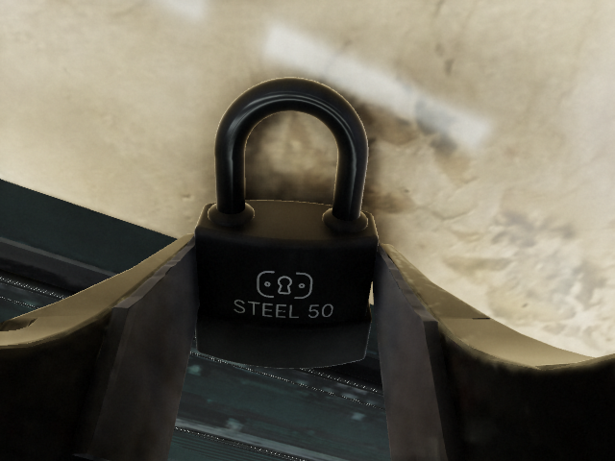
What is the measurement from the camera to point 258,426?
21.9 centimetres

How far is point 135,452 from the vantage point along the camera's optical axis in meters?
0.097

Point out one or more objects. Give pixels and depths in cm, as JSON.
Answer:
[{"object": "black padlock", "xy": [298, 306], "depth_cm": 13.8}]

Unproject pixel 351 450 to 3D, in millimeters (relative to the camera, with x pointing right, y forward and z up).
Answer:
(22, 228, -110)

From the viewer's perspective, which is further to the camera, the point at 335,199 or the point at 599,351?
the point at 599,351

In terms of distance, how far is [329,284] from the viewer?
0.134 meters

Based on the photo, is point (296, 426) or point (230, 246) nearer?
point (230, 246)

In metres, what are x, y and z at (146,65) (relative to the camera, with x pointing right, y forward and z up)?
(-0.045, 0.127, 0.046)

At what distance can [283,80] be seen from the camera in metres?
0.114

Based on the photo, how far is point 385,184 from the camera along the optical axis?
146mm

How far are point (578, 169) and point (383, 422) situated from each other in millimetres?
138

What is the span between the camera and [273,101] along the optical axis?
0.114 m

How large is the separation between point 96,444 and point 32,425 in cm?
1.6

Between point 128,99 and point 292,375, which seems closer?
point 128,99

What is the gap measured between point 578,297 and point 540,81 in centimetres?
8.8

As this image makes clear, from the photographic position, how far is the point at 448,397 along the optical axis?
79 millimetres

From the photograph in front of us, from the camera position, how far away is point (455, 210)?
0.151 meters

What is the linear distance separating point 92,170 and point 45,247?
2.17 inches
